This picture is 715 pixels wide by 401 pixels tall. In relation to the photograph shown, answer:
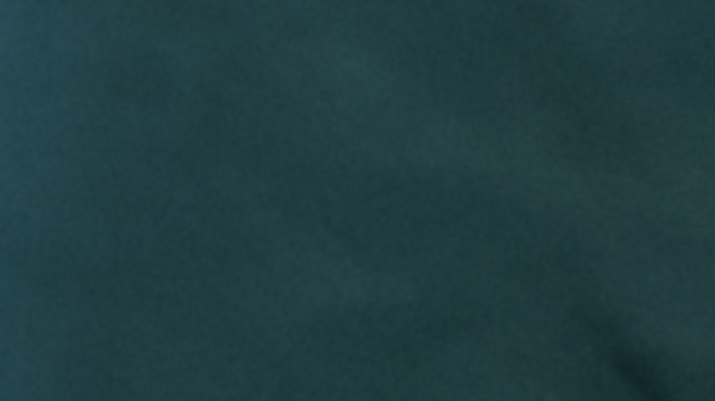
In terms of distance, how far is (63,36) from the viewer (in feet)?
0.469

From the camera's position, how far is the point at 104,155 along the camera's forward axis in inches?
5.30

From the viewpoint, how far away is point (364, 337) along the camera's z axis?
12.8cm

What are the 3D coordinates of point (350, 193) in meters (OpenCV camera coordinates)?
(-0.001, -0.001, 0.136)

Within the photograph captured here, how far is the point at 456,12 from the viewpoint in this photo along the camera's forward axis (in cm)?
15.2

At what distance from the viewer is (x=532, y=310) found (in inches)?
5.20

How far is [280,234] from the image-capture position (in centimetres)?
13.2

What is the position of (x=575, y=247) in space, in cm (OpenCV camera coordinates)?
(2.3, 0.5, 13.7)

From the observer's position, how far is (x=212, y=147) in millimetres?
137

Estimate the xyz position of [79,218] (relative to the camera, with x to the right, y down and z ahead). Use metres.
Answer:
(-0.029, 0.002, 0.130)

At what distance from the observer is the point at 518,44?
0.494 ft

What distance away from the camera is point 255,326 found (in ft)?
0.415
